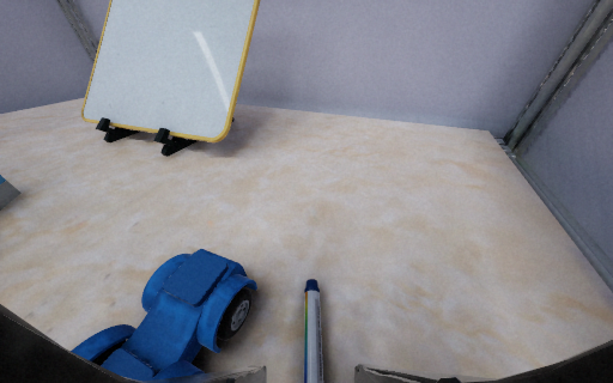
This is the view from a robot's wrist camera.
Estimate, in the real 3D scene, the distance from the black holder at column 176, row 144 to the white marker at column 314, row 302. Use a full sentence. The segment joining the black holder at column 176, row 144 and the white marker at column 314, row 302 has a length of 12.6 inches.
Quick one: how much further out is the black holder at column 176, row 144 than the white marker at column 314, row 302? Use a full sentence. The camera's distance to the black holder at column 176, row 144 is greater than its distance to the white marker at column 314, row 302 by 7.4 inches.
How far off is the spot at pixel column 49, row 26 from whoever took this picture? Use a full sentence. The image puts the spot at pixel column 49, row 26 at a depth of 23.0 inches.
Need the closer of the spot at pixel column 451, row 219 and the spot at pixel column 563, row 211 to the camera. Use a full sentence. Measured from the camera, the closer of the spot at pixel column 451, row 219 and the spot at pixel column 563, row 211 is the spot at pixel column 451, row 219.
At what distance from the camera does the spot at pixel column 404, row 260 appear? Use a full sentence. The camera sees the spot at pixel column 404, row 260 at a depth of 6.2 inches.
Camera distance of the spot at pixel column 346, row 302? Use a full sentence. The distance from the camera to the spot at pixel column 346, row 302 comes out to 5.3 inches.
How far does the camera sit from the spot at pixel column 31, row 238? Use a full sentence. The camera sees the spot at pixel column 31, row 238 at a depth of 7.2 inches.
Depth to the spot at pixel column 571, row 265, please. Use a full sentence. From the viewpoint of this photo, the spot at pixel column 571, row 265 is 6.0 inches away.
